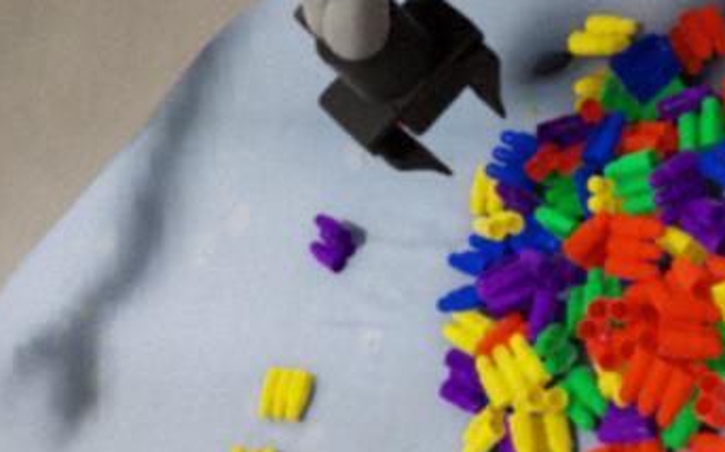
### How far away from the viewer does the yellow block near column 508, row 377 sit?
A. 49.8 centimeters B. 90.6 centimeters
B. 90.6 centimeters

### Judging from the image, how far is the blue block near column 721, row 159 from the yellow block near column 508, row 377?
A. 36.2 centimeters B. 20.0 centimeters
B. 20.0 centimeters

### Tell me the distance from the camera to the spot at pixel column 360, row 30.
A. 53.1 centimeters B. 116.6 centimeters C. 78.7 centimeters D. 172.9 centimeters
C. 78.7 centimeters

### distance from camera to the blue block near column 721, row 159?
A. 23.7 centimeters B. 86.9 centimeters C. 166.3 centimeters D. 45.4 centimeters
B. 86.9 centimeters

